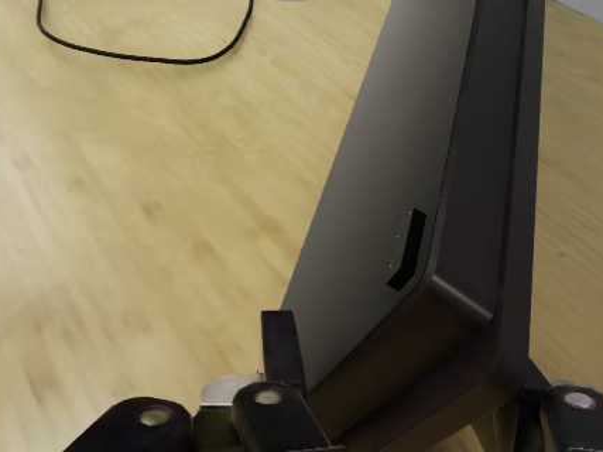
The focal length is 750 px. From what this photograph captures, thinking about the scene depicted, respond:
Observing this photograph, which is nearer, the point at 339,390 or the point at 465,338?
the point at 465,338

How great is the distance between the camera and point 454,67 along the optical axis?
20.2 cm

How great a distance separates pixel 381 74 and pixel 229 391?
0.22 meters

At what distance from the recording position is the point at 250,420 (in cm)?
11.6

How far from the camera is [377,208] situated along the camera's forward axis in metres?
0.20

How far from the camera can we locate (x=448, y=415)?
0.447 feet

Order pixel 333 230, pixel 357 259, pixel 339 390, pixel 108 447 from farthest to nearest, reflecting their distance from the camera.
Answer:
1. pixel 333 230
2. pixel 357 259
3. pixel 339 390
4. pixel 108 447

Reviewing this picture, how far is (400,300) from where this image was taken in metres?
0.14

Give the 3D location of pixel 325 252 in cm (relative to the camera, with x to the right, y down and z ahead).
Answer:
(0.8, 0.8, 24.2)

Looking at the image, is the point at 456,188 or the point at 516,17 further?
the point at 516,17

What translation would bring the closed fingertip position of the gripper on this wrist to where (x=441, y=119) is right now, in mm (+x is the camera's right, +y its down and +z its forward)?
(17, -55, 13)

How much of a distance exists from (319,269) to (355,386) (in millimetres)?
78

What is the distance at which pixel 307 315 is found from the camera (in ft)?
0.72

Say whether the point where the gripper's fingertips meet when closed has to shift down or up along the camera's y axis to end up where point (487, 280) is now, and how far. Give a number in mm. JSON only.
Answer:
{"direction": "up", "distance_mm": 18}

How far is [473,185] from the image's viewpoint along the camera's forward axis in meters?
0.16

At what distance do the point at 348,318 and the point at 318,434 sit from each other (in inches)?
2.46

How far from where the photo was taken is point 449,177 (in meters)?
0.16

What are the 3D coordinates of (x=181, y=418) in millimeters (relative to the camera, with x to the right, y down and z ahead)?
(-19, 30, 116)

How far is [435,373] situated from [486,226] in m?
0.03

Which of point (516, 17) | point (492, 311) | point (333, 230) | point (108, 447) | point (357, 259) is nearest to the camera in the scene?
point (108, 447)

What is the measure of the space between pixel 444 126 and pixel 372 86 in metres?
0.16

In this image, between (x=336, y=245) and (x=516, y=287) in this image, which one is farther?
(x=336, y=245)

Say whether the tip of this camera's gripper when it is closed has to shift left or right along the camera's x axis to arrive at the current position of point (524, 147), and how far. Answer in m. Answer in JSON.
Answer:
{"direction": "right", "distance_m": 0.033}

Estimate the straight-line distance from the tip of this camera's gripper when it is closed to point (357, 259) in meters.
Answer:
0.03

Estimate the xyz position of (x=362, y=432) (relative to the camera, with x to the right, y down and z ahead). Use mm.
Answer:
(13, 44, 161)

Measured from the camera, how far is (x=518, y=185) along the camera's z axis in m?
0.16

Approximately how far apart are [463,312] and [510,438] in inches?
0.99
